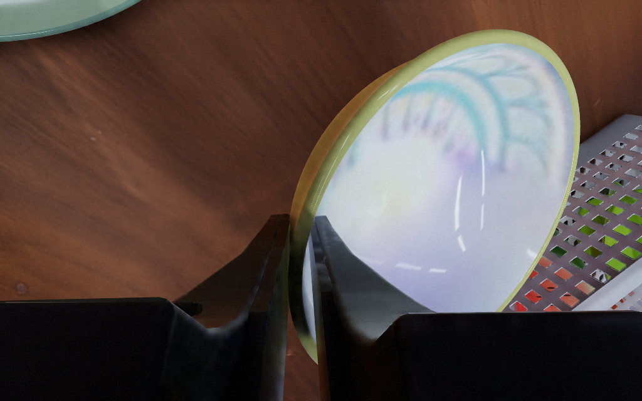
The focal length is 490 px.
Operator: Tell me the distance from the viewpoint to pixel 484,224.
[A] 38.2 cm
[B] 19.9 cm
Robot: B
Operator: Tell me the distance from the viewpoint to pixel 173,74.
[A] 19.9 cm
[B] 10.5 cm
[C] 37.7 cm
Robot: A
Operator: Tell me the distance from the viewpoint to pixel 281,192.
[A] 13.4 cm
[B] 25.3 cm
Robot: B
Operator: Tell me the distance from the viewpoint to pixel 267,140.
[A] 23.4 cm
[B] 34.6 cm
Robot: A
